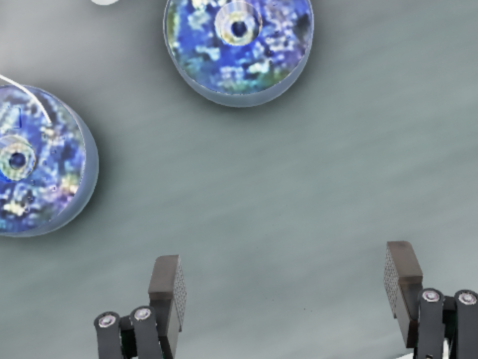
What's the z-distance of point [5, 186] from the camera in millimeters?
Approx. 218 millimeters

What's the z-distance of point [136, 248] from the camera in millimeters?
Approx. 235 millimeters

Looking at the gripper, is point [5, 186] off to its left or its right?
Left

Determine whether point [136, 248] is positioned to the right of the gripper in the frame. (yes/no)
No

